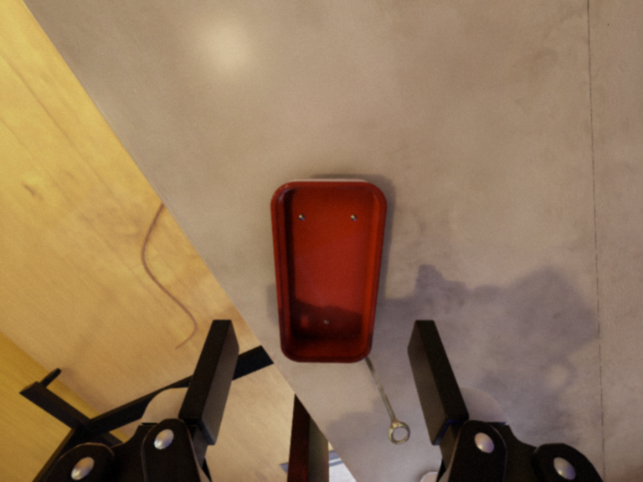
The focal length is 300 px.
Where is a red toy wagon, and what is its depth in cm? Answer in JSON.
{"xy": [322, 277], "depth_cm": 15.7}
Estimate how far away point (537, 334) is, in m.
0.21
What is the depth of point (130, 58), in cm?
13.7
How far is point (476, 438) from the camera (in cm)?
8.1
